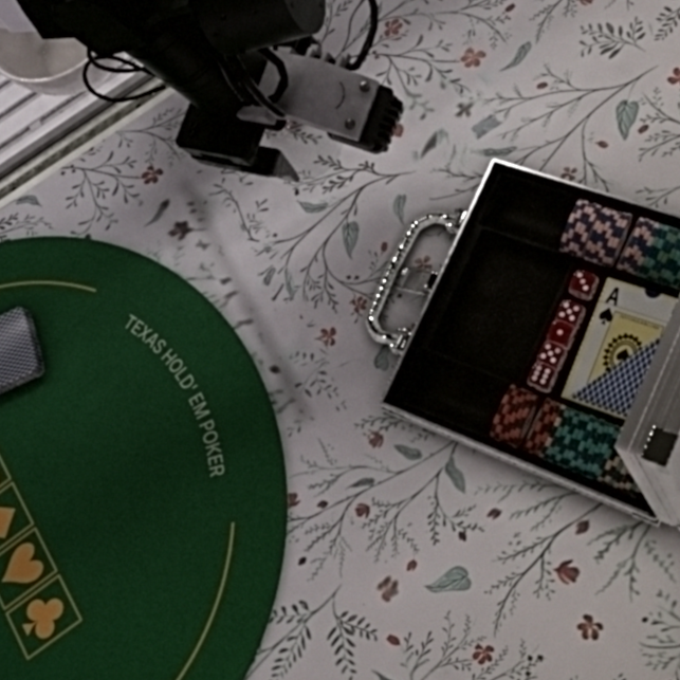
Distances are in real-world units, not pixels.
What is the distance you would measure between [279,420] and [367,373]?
7.7cm

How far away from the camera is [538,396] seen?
824 millimetres

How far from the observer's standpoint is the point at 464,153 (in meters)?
0.914

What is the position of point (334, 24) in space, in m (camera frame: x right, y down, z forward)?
(-0.005, -0.267, 0.984)

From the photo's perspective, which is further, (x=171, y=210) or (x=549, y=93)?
(x=171, y=210)

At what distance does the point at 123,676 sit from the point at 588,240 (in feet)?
1.542

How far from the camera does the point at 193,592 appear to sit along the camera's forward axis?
34.28 inches

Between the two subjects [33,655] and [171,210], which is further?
[171,210]

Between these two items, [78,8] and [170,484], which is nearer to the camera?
[78,8]

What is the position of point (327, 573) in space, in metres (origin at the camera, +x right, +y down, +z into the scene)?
(-0.009, 0.170, 0.848)

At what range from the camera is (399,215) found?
0.915m

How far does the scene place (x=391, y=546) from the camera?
33.09 inches

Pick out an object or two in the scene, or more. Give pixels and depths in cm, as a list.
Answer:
- green poker mat (132, 595): 88.4 cm

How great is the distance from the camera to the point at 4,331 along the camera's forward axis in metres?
0.971

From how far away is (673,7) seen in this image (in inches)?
35.43

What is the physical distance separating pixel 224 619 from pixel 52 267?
1.124ft

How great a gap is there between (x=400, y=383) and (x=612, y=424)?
0.503ft

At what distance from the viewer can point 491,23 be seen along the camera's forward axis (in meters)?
0.941
